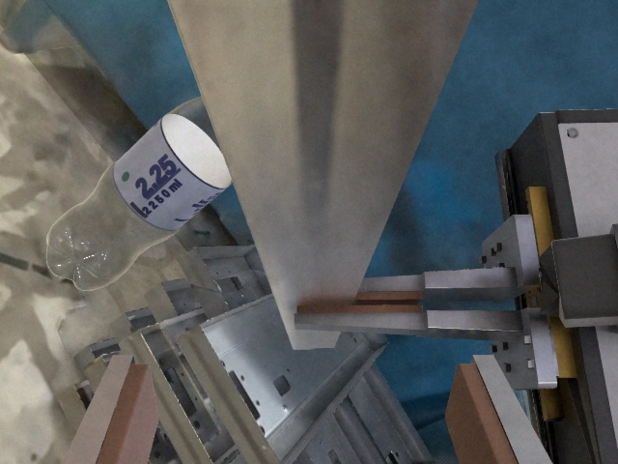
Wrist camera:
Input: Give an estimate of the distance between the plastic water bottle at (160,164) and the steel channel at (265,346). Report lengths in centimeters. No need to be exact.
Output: The distance is about 22 cm.
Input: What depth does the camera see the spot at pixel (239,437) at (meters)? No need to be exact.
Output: Approximately 0.41 m.
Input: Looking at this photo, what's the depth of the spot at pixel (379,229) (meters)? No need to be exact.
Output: Its depth is about 0.11 m.
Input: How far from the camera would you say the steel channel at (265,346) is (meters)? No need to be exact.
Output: 0.53 m.
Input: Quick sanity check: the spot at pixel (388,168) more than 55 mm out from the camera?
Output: yes
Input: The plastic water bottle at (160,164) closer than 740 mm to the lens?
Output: yes
